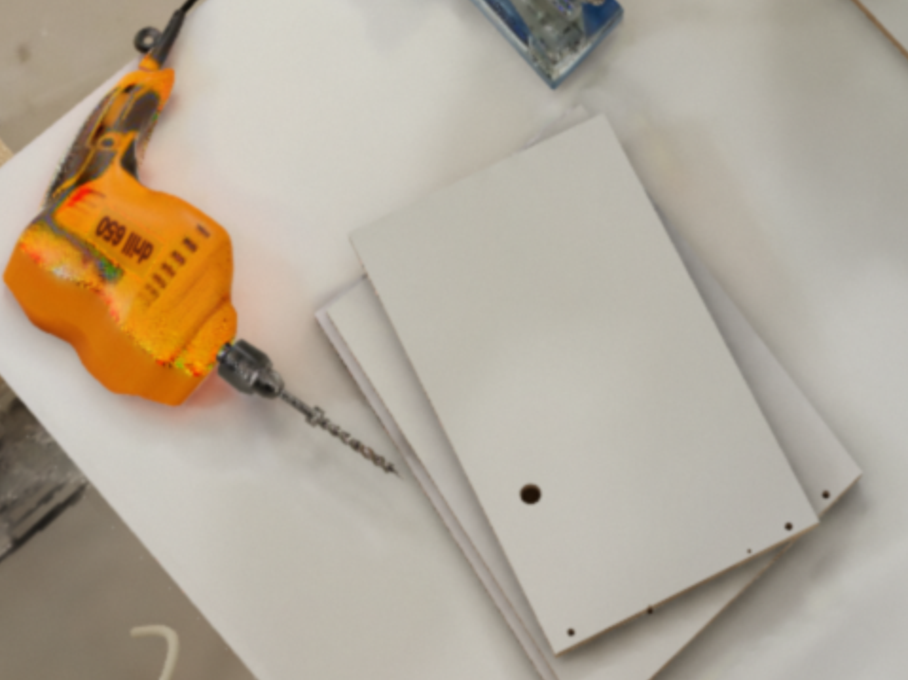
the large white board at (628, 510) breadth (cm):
23
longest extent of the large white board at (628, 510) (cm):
39
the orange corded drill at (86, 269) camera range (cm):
260
